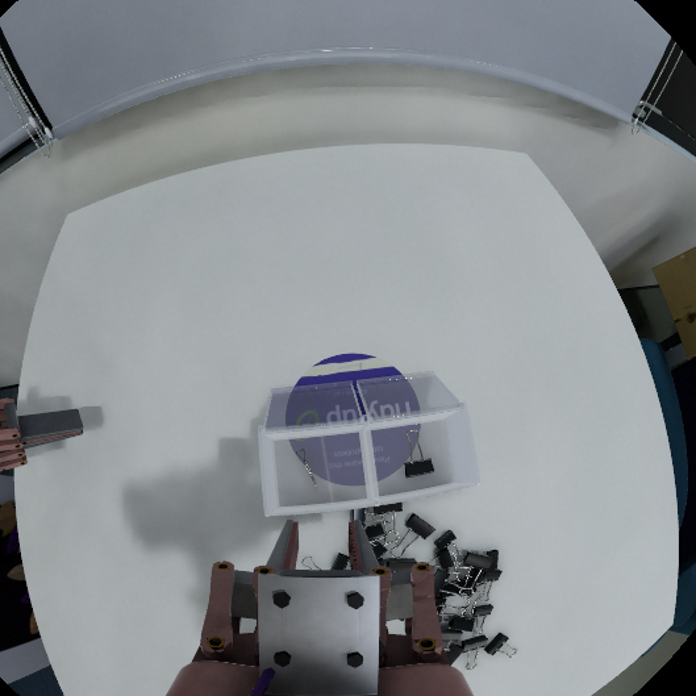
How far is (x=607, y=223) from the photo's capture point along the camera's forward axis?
2.469 feet

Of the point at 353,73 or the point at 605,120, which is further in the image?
the point at 605,120

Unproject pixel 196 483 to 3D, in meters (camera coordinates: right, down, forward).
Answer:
(-0.140, 0.128, 0.258)

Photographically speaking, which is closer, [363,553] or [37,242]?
[363,553]

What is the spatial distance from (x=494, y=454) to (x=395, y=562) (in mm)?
139

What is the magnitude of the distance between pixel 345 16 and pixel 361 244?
0.309 m

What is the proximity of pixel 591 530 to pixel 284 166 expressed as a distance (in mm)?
633

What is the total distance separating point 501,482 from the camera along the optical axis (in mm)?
271

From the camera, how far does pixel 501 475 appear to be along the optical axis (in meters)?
0.274

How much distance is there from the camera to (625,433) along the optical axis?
0.291 m

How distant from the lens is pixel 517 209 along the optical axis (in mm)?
417

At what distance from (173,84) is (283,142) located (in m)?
0.207

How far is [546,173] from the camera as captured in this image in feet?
1.846

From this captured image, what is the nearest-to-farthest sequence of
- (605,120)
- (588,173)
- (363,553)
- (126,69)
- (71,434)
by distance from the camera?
(363,553)
(71,434)
(126,69)
(605,120)
(588,173)

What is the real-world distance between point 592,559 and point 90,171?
2.956 ft

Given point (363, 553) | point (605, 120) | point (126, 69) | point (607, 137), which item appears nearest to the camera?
point (363, 553)

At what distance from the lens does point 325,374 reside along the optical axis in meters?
0.305

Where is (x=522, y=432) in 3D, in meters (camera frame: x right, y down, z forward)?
(0.182, 0.086, 0.291)

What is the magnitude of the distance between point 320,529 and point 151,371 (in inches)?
9.22

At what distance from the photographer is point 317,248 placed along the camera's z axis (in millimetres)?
363

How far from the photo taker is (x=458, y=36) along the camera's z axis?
271mm

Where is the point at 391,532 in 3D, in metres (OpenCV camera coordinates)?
(0.041, 0.164, 0.252)

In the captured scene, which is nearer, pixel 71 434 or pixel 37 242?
pixel 71 434
